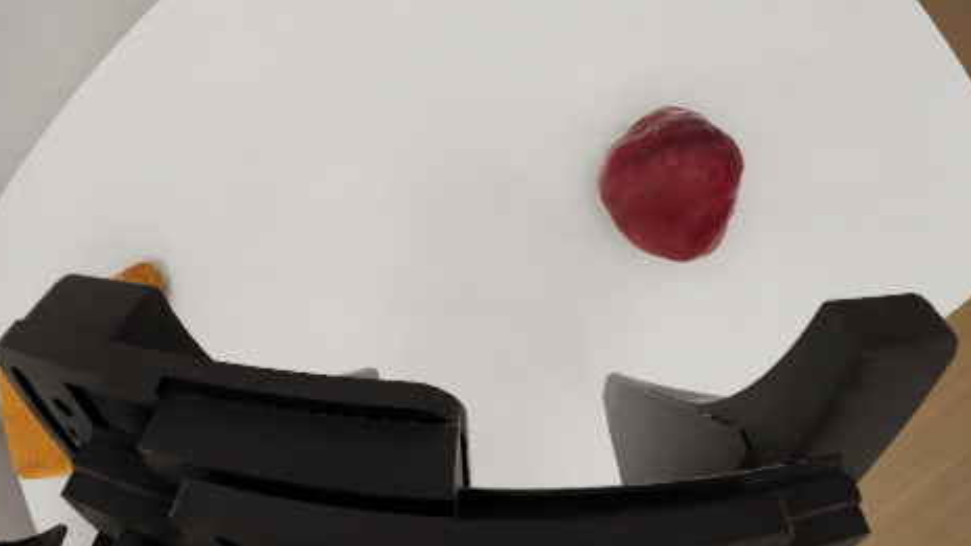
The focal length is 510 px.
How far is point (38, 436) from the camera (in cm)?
28.7
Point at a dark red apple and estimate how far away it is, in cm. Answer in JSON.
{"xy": [676, 203], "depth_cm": 22.7}
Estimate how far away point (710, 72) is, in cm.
29.5
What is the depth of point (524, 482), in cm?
28.2
